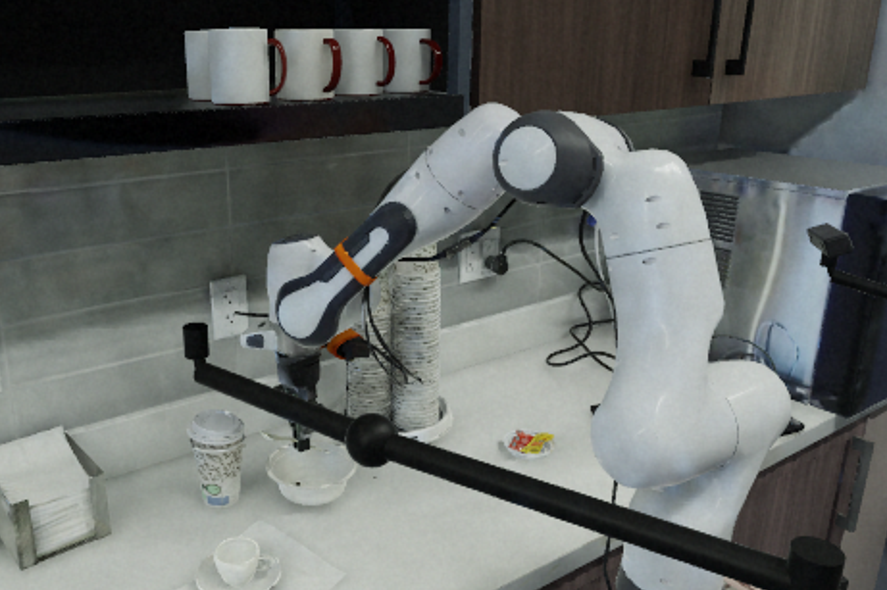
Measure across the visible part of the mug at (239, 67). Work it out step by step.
True size ≈ 9.9 cm
Opposite edges: (209, 67), (286, 67)
Apparent size = 286 - 209 = 77 px
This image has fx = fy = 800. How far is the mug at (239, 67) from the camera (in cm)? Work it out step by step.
Distance from the camera = focal length * true size / apparent size = 800 * 9.9 / 77 = 102.9 cm
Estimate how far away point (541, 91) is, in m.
1.27
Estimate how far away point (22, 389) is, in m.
1.29
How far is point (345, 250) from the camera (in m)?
1.04
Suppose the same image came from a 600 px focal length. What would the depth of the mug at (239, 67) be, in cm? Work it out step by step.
Distance from the camera = focal length * true size / apparent size = 600 * 9.9 / 77 = 77.1 cm
